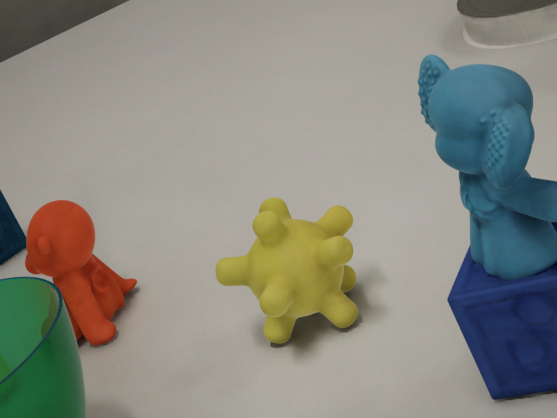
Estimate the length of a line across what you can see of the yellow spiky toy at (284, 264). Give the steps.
Actual span ≈ 7.1 cm
Endpoints: (281, 199), (289, 338)
Span in the image = √((289 - 281)² + (338 - 199)²) = 139 px
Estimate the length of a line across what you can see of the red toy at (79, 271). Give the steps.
Actual span ≈ 7.6 cm
Endpoints: (37, 210), (111, 317)
Span in the image = √((111 - 37)² + (317 - 210)²) = 130 px
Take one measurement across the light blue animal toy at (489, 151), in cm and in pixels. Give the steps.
Actual span ≈ 8.8 cm
Endpoints: (466, 65), (524, 277)
Span in the image = √((524 - 466)² + (277 - 65)²) = 220 px
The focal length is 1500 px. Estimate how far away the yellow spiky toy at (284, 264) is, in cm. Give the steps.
Depth = focal length × actual span / span in the image = 1500 × 7.1 / 139 = 76.6 cm
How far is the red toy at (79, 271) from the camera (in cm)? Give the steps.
Depth = focal length × actual span / span in the image = 1500 × 7.6 / 130 = 87.7 cm
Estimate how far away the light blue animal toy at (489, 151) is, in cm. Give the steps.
Depth = focal length × actual span / span in the image = 1500 × 8.8 / 220 = 60.0 cm
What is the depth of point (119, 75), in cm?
135.4
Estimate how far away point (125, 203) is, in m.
1.046
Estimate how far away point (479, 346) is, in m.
0.621
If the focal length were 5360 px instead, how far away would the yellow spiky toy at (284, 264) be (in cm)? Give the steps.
Depth = focal length × actual span / span in the image = 5360 × 7.1 / 139 = 273.8 cm
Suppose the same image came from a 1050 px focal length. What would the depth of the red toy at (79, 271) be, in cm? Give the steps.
Depth = focal length × actual span / span in the image = 1050 × 7.6 / 130 = 61.4 cm
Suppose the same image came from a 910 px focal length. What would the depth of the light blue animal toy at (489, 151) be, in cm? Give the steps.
Depth = focal length × actual span / span in the image = 910 × 8.8 / 220 = 36.4 cm
